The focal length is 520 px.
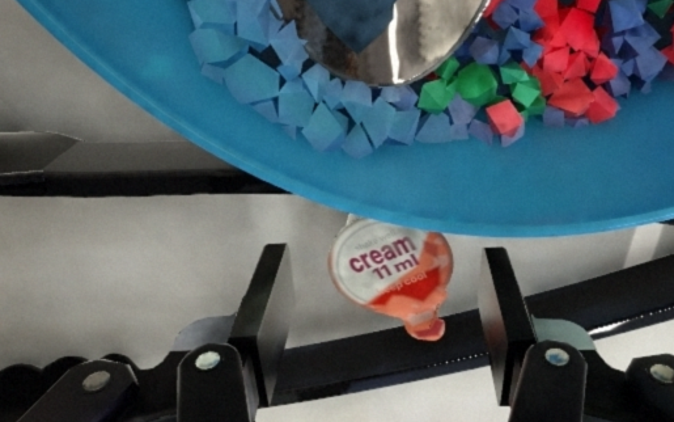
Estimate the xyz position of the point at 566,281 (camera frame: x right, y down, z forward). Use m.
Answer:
(0.080, 0.024, 0.173)

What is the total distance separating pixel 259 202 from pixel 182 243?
32 millimetres

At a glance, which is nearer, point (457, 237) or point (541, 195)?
point (541, 195)

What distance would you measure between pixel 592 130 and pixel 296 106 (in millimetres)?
56

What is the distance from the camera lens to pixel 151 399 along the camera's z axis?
0.103m

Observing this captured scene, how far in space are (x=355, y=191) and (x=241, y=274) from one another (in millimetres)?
105

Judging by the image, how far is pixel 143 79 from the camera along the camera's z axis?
8.3 centimetres

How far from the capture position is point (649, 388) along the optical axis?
0.280ft

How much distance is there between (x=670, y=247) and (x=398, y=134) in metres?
0.122

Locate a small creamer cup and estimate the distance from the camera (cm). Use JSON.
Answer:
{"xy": [365, 257], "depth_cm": 14.2}

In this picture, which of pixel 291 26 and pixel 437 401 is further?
pixel 437 401

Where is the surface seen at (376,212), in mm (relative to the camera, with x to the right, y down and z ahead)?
(7, 0, 87)

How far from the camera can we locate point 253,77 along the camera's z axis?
0.297 feet

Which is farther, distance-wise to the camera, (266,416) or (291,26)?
(266,416)

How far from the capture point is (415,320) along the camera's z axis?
153mm

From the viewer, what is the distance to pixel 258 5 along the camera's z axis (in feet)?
0.280

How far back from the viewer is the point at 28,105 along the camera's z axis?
0.526 ft

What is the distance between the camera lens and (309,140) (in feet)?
0.303
